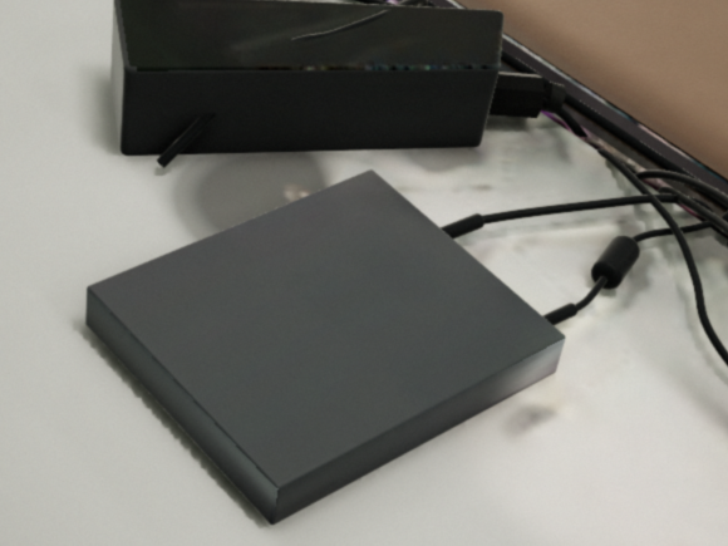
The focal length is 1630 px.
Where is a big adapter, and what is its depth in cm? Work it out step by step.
Position in the image: (388, 64)
Opposite edges: (327, 2), (327, 150)
Size in the image = 150 - 2 = 148 px
True size ~ 8.1 cm
Depth = focal length * true size / size in the image = 1630 * 8.1 / 148 = 89.2 cm
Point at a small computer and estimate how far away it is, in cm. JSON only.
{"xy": [291, 311], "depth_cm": 73.0}
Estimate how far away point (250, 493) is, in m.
0.668
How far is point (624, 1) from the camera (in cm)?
102.7
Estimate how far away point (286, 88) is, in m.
0.833
